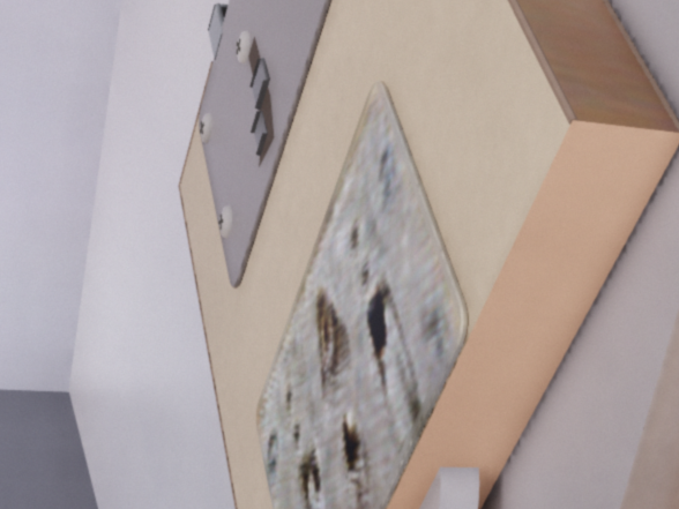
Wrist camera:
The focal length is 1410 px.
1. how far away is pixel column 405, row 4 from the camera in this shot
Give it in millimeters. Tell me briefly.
Approximately 211 mm.
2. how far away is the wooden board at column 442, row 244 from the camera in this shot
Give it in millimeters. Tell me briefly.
Approximately 190 mm.
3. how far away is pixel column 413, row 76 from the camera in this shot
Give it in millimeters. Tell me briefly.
Approximately 206 mm.
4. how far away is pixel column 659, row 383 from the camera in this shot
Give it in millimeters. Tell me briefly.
Approximately 166 mm.
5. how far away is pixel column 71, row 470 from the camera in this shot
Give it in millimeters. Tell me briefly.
Approximately 528 mm.
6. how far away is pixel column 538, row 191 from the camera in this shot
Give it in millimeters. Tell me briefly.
Approximately 165 mm.
